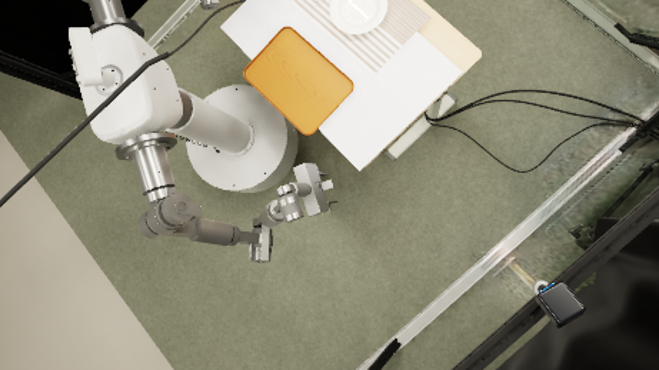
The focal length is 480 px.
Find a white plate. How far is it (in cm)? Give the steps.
Pixel: (350, 13)
Opposite edges: (330, 6), (387, 6)
Span in pixels = 387 - 330 = 57 px
Real span ≈ 20.7 cm
Distance from the camera = focal length * real span / span in pixels = 480 * 20.7 / 57 = 174.3 cm
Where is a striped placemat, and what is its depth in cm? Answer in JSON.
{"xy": [375, 53], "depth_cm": 174.4}
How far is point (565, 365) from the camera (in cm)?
127.3
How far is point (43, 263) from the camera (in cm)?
274.7
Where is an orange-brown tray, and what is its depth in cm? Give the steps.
Pixel: (313, 87)
Opposite edges: (263, 47), (332, 112)
Span in pixels = sqrt((332 - 263)^2 + (112 - 47)^2) = 95 px
Real span ≈ 37.7 cm
Distance from the camera = focal length * real span / span in pixels = 480 * 37.7 / 95 = 190.5 cm
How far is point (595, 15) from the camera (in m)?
2.198
